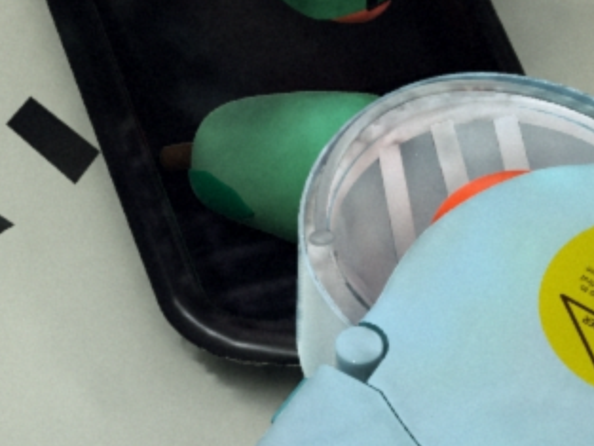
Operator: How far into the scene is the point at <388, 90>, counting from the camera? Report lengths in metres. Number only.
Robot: 1.32
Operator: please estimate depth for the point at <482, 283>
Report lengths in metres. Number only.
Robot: 1.00
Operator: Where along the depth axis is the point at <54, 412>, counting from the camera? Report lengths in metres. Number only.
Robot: 1.23
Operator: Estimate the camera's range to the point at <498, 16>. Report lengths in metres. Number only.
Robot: 1.31
